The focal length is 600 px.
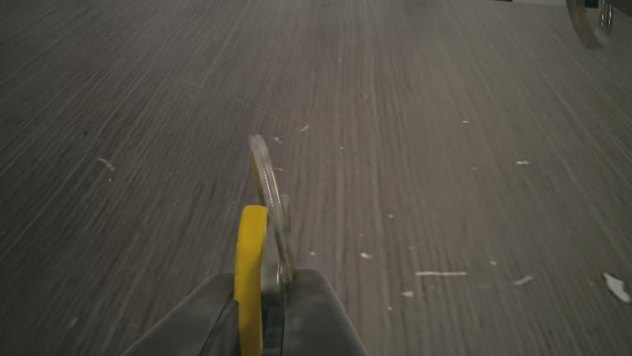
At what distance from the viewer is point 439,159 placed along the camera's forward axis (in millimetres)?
263

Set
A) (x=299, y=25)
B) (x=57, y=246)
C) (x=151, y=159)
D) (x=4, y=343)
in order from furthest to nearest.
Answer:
(x=299, y=25) > (x=151, y=159) > (x=57, y=246) > (x=4, y=343)

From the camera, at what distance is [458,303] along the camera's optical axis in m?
0.183

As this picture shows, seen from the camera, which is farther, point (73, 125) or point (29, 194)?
point (73, 125)

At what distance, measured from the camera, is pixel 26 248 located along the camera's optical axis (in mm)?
192

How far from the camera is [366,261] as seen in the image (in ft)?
0.650

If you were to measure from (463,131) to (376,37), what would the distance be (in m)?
0.143

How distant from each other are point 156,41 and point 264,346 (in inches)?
13.62

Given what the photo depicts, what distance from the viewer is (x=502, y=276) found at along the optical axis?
0.644ft

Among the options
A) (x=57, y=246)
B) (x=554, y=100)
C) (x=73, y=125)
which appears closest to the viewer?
(x=57, y=246)

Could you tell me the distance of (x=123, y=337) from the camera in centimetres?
16.3

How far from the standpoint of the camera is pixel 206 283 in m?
0.072

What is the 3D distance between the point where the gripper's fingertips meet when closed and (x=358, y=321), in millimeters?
98

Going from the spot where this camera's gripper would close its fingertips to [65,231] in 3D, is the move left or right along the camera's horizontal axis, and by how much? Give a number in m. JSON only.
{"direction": "left", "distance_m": 0.077}

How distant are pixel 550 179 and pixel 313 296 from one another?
21.4cm

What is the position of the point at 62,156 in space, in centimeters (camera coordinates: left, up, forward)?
(10.2, 0.9, 24.4)

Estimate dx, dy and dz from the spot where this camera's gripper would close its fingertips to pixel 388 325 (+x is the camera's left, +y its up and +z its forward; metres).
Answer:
(-0.027, -0.023, 0.093)

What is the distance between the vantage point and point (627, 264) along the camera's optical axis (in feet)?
0.676

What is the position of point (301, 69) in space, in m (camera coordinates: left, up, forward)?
(0.008, 0.062, 0.347)

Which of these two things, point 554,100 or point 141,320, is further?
point 554,100

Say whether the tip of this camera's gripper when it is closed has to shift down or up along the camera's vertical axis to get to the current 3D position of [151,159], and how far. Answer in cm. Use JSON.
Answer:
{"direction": "up", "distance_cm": 2.7}

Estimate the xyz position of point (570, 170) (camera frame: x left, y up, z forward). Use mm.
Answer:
(-111, 3, 262)

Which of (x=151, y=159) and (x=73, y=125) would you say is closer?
(x=151, y=159)

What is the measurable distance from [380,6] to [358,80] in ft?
0.546

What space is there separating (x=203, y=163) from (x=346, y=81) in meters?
0.120

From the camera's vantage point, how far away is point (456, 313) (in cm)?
18.0

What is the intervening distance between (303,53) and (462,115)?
0.113m
